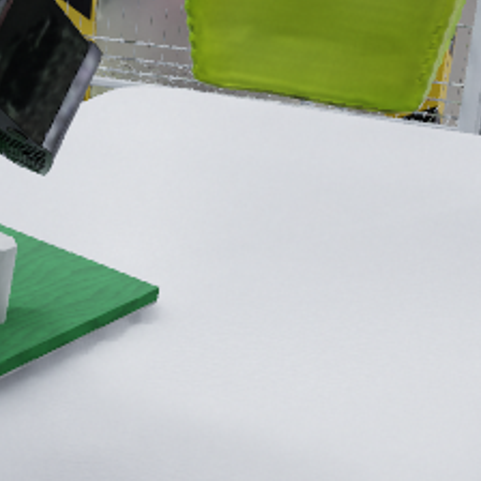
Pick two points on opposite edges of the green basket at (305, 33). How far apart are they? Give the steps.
True size ≈ 33.3 cm
Edge pixels: (185, 6), (454, 27)
Size in pixels = √((454 - 185)² + (27 - 6)²) = 270 px
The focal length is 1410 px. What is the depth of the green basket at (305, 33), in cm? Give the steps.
Depth = focal length · true size / size in pixels = 1410 · 33.3 / 270 = 173.9 cm
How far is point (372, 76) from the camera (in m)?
1.713
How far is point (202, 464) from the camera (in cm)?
37.6
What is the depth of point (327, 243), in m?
0.590
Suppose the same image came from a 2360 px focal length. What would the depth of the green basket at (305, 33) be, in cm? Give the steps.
Depth = focal length · true size / size in pixels = 2360 · 33.3 / 270 = 291.1 cm
